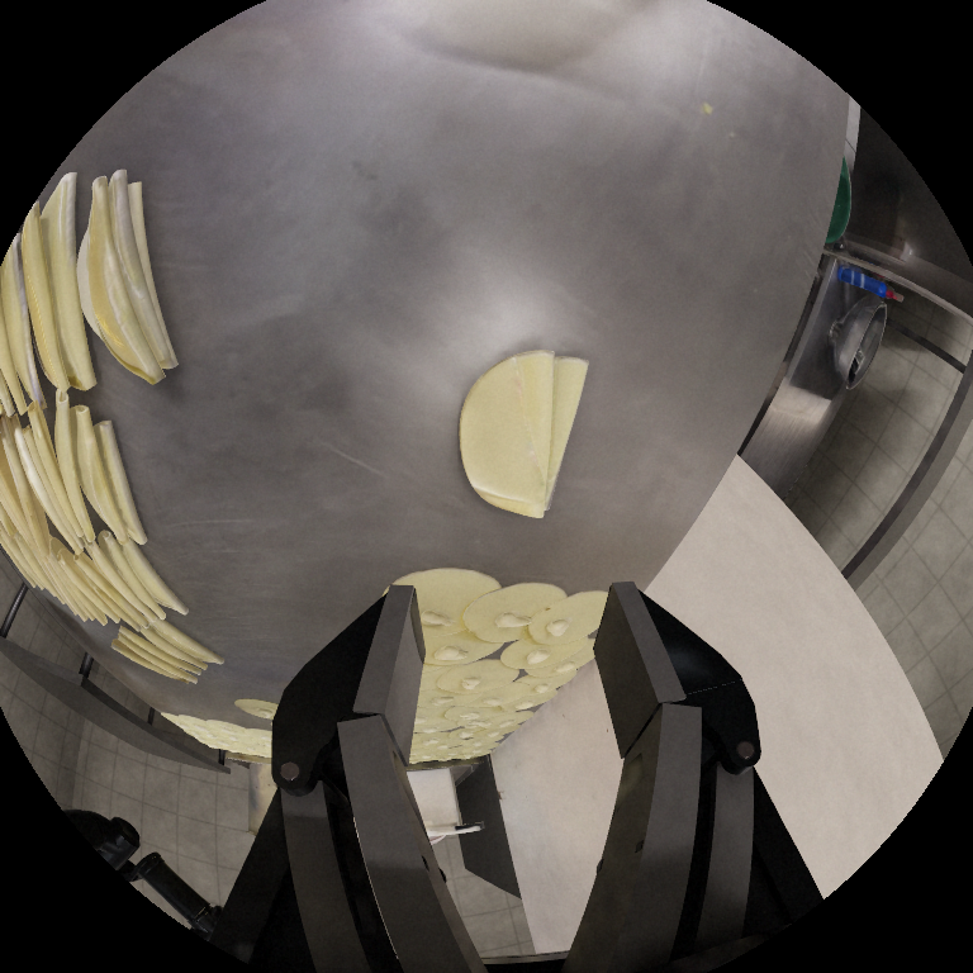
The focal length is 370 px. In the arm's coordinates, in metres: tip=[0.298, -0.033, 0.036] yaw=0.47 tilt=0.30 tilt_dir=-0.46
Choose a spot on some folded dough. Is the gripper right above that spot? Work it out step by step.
Folded dough: pixel (512, 440)
Where the gripper would land: (464, 439)
Error right in the picture ≈ 0.020 m
Error up in the picture ≈ 0.002 m
Picture right, in the arm's axes = (cos(yaw), sin(yaw)) = (cos(0.47), sin(0.47)) = (0.892, 0.453)
Picture up, in the arm's axes = (-sin(yaw), cos(yaw)) = (-0.453, 0.892)
Move = error right × picture right + error up × picture up = 0.020 × (0.892, 0.453) + 0.002 × (-0.453, 0.892) = (0.017, 0.011) m
Goal = tip + move = (0.298, -0.033) + (0.017, 0.011) = (0.315, -0.022) m
Distance to move = √(0.017² + 0.011²) = 0.02025 m
Lined up (within 0.02 m)? 0.02025 ≥ 0.02, so no
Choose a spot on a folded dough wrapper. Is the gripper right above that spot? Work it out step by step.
Folded dough wrapper: pixel (114, 550)
Where the gripper would land: (464, 439)
Error right in the picture ≈ -0.240 m
Error up in the picture ≈ -0.041 m
Picture right, in the arm's axes = (cos(yaw), sin(yaw)) = (cos(0.47), sin(0.47)) = (0.892, 0.453)
Picture up, in the arm's axes = (-sin(yaw), cos(yaw)) = (-0.453, 0.892)
Move = error right × picture right + error up × picture up = -0.240 × (0.892, 0.453) + (-0.041) × (-0.453, 0.892) = (-0.196, -0.145) m
Goal = tip + move = (0.298, -0.033) + (-0.196, -0.145) = (0.102, -0.178) m
Distance to move = √((-0.196)² + (-0.145)²) = 0.244 m
Lined up (within 0.02 m)? 0.244 ≥ 0.02, so no
